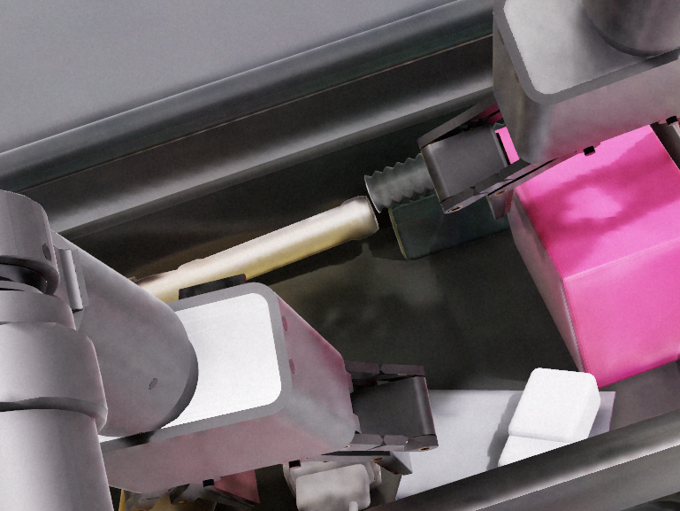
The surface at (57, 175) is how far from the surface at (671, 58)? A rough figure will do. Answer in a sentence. They're about 42 cm apart.
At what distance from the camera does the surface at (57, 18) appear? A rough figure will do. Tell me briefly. Somewhere near 85 cm.
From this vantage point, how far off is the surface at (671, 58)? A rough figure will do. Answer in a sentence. The depth is 55 cm.
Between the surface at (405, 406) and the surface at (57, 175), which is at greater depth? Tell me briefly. The surface at (57, 175), I'd say.
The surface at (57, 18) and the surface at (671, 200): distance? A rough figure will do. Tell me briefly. Looks like 33 cm.
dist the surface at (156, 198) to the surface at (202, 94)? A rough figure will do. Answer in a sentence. It's about 9 cm.
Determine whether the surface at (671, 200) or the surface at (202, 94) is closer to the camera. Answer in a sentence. The surface at (671, 200) is in front.
